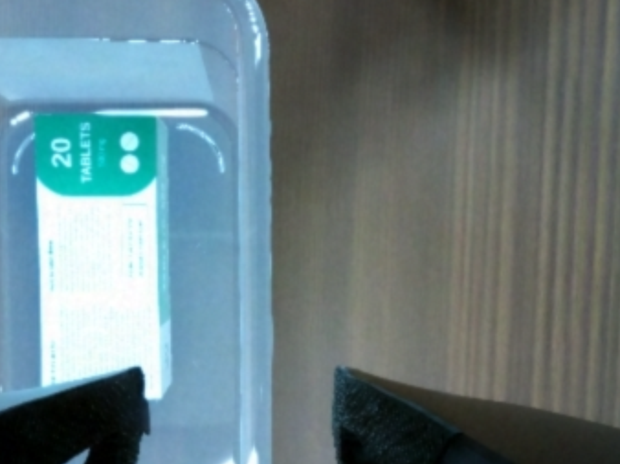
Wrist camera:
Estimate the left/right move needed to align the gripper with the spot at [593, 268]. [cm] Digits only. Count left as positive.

-16

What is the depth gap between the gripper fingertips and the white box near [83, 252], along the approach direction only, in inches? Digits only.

4

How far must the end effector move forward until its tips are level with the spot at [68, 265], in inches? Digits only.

4

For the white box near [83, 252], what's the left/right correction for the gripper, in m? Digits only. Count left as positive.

+0.07

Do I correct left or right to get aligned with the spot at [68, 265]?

left

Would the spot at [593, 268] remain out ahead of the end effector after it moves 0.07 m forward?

Yes

